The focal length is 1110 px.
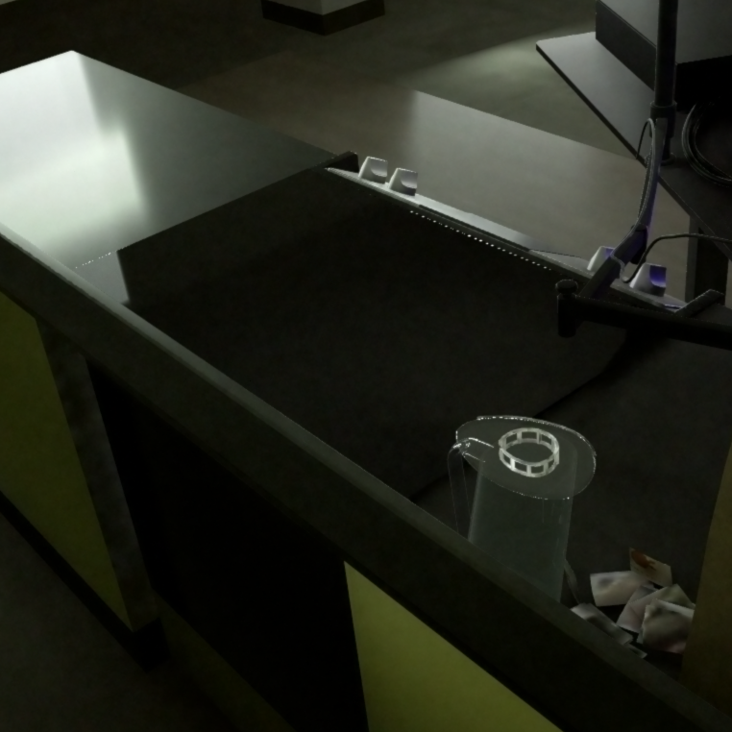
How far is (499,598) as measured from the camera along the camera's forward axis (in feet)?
3.15

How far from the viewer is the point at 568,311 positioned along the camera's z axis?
4.222ft

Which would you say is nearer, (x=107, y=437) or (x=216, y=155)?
(x=107, y=437)

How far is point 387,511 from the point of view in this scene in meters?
1.05

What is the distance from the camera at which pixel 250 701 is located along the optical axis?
1899 mm

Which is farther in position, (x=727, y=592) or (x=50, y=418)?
(x=50, y=418)

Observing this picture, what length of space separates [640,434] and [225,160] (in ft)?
3.51

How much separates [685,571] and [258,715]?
1030mm

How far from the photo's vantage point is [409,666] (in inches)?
46.64

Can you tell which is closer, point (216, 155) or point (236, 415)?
point (236, 415)

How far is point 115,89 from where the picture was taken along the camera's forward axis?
2440mm

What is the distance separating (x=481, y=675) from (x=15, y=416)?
4.241ft

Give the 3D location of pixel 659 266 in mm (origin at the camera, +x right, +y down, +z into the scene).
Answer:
(404, -137, 1536)

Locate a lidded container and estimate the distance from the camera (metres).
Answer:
[515, 459], 0.948 metres

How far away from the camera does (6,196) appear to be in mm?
2014

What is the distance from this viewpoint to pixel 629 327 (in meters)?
1.25

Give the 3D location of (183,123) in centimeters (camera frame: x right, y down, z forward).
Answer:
(-36.6, -48.8, 222.8)

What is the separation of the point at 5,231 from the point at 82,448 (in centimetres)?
40.4
